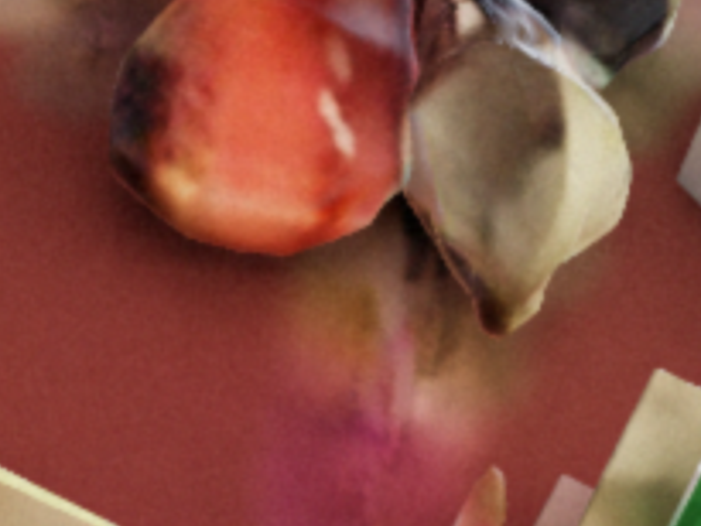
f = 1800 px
Prompt: Camera distance of the spot at pixel x=182, y=73? Don't use digits.
Response: seventy-four centimetres

Prompt: distance from camera to the spot at pixel x=35, y=49? Don't use digits.
Response: eighty-four centimetres

Prompt: How far apart are the spot at pixel x=114, y=479 and the spot at pixel x=665, y=377 in real space, point to point? Don't use digits.
Response: twenty-one centimetres

Prompt: What distance is the spot at pixel x=275, y=428 from the camera at? Don't use digits.
Response: seventy-one centimetres

